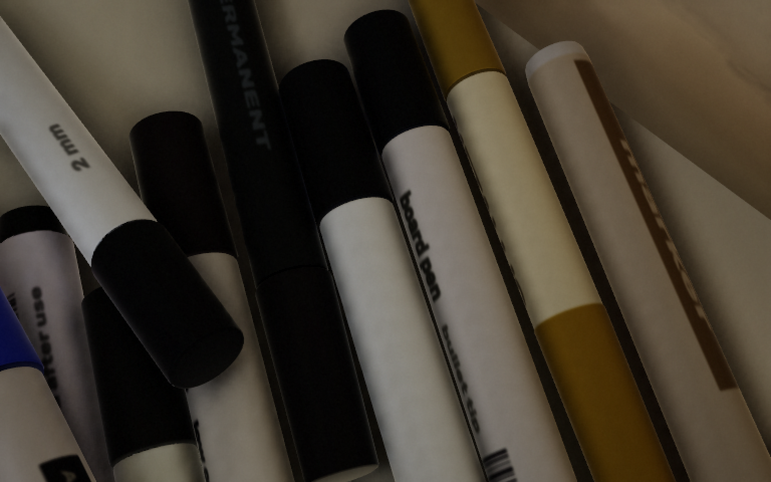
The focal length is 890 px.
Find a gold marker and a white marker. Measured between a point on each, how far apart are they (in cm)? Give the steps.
Gold marker: at (545, 232), depth ≈ 17.1 cm
White marker: at (394, 379), depth ≈ 16.2 cm
Difference across the image ≈ 4.0 cm
Depth difference = 17.1 - 16.2 = 0.9 cm
Straight-line distance = √(difference across the image² + depth difference²) = √(4.0² + 0.9²) = 4.1 cm
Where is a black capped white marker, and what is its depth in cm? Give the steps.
Position in the image: (441, 231)
Edges: (437, 325), (510, 299)
Apparent span = √((510 - 437)² + (325 - 299)²) = 77 px
Physical span ≈ 1.5 cm
Depth = focal length × physical span / apparent span = 890 × 1.5 / 77 = 17.3 cm
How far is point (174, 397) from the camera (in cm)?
16.8
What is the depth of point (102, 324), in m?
0.171
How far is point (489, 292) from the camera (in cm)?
16.7
